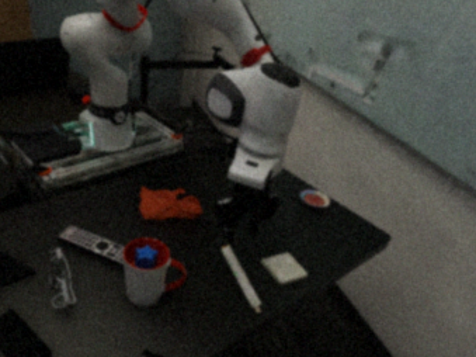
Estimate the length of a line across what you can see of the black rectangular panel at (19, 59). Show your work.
True size: about 23.5 cm
Edge pixels: (18, 40), (23, 94)
Apparent size = sqrt((23 - 18)^2 + (94 - 40)^2) = 54 px
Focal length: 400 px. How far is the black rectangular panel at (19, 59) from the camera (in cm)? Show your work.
Depth = focal length * true size / apparent size = 400 * 23.5 / 54 = 174.1 cm
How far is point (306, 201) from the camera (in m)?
1.162
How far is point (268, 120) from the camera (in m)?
0.641
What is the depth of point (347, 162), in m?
1.763
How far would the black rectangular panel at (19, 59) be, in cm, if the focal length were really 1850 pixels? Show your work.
Depth = focal length * true size / apparent size = 1850 * 23.5 / 54 = 805.1 cm
